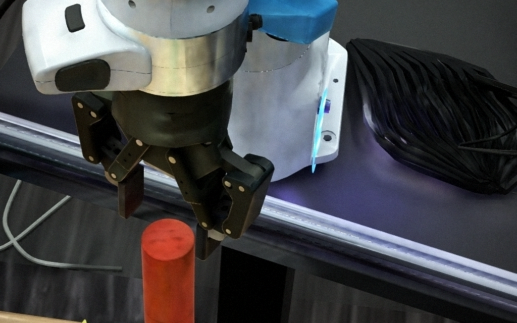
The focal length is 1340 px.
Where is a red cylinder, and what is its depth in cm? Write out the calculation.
Location: (174, 267)
Edges: (142, 270), (194, 270)
Span in pixels = 194 − 142 = 52 px
Real span ≈ 3.7 cm
Distance = focal length × real span ÷ span in pixels = 1340 × 3.7 ÷ 52 = 95.3 cm
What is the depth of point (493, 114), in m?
1.394
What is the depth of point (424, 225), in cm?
130.2
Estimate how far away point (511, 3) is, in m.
1.525
